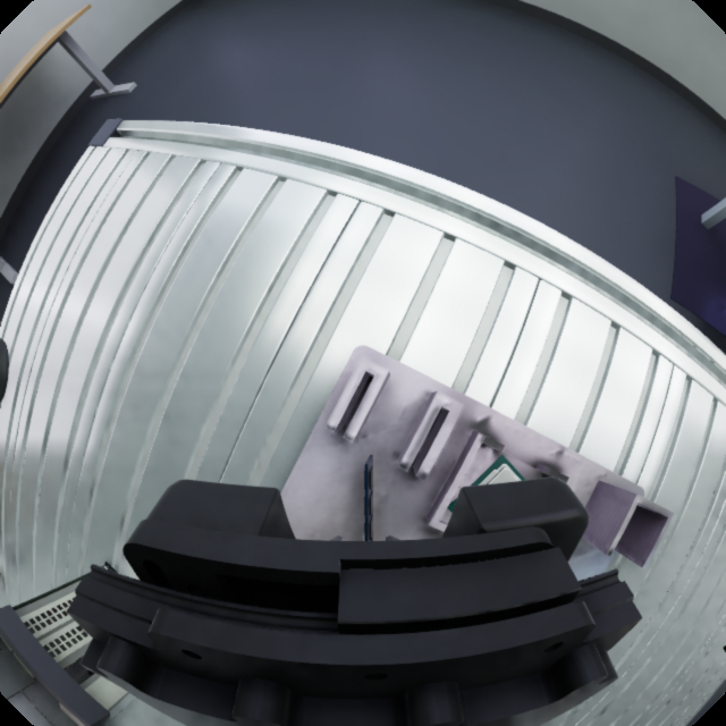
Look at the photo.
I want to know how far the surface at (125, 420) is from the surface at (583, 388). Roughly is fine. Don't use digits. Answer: thirty centimetres
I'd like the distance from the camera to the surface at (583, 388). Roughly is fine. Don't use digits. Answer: seventeen centimetres
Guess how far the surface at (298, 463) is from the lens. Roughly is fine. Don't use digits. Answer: eighteen centimetres
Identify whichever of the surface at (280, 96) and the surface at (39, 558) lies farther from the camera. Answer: the surface at (280, 96)
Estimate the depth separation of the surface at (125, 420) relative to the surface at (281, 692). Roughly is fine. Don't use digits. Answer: seventeen centimetres
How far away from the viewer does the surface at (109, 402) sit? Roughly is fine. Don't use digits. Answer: twenty centimetres
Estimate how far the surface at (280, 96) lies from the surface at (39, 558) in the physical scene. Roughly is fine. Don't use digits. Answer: one hundred sixty-four centimetres
